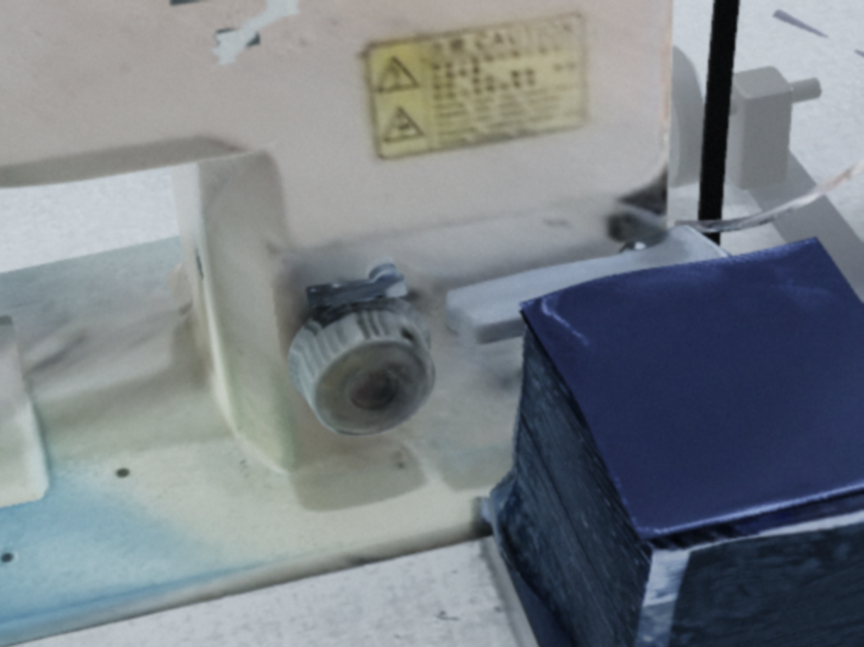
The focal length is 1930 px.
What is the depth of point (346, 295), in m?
0.562
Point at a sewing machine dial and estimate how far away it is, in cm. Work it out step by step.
Pixel: (366, 349)
Opposite edges: (289, 378), (431, 360)
Span in the image = √((431 − 289)² + (378 − 360)²) = 143 px
Real span ≈ 4.4 cm
Depth = focal length × real span ÷ span in the image = 1930 × 4.4 ÷ 143 = 59.4 cm
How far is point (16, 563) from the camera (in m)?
0.598
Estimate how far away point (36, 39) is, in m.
0.506
